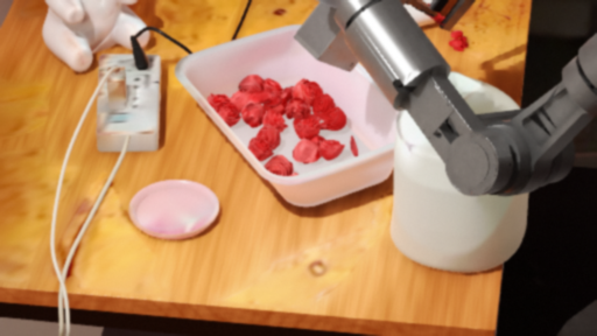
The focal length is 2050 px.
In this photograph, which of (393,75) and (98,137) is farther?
(98,137)

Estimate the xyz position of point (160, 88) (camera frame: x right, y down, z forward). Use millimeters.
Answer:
(-174, -101, 2590)

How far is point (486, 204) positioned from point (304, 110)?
0.36m

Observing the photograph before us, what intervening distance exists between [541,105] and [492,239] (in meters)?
0.27

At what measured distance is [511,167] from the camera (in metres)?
2.05

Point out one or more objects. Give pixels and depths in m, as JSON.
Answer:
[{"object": "red rose", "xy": [274, 137], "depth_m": 2.491}, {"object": "black plug", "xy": [142, 57], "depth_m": 2.584}, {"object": "round pink dish", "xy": [188, 208], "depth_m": 2.414}]

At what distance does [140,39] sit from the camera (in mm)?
2654

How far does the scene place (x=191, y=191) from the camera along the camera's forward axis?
95.97 inches

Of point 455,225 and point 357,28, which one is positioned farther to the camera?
point 455,225

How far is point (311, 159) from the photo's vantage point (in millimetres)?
2469

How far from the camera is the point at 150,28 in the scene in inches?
100.68

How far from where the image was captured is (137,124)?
2500 millimetres

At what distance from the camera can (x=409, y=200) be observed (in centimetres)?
228.1

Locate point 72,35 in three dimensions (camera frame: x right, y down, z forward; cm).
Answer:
(-28.8, -16.9, 262.5)

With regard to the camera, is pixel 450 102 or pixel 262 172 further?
pixel 262 172

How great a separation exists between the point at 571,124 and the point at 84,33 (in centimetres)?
81.8

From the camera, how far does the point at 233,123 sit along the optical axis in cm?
252.7

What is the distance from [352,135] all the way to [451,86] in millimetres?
430
